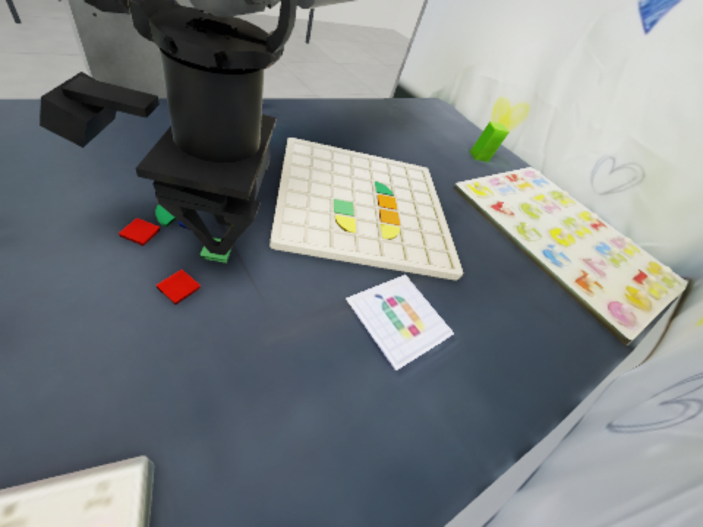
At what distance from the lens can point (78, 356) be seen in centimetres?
20.8

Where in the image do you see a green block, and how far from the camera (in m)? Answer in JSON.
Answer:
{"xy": [485, 145], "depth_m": 0.570}

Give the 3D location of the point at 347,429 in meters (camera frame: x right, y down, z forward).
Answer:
(-0.004, 0.122, 0.232)

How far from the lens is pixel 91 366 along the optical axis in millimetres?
206

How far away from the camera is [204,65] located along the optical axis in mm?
153

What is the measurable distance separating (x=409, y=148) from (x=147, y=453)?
0.533 metres

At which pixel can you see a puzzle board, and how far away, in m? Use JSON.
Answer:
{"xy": [618, 286], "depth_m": 0.437}

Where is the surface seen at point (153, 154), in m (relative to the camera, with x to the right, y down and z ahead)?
(-0.123, -0.067, 0.185)

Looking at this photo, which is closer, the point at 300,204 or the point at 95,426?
the point at 95,426

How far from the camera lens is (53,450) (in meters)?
0.174

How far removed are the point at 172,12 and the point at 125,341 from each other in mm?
216

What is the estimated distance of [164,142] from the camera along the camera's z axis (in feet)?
0.639

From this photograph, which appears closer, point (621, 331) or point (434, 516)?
point (434, 516)

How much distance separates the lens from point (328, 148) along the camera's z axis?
45.8cm

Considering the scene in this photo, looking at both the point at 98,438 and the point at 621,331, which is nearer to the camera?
the point at 98,438

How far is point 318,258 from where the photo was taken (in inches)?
13.00

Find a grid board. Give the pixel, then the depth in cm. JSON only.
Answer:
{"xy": [305, 160], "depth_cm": 42.8}

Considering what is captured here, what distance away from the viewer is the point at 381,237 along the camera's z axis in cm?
36.3

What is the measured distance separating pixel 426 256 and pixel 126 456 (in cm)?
31.7

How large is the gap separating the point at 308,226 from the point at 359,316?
11.6cm
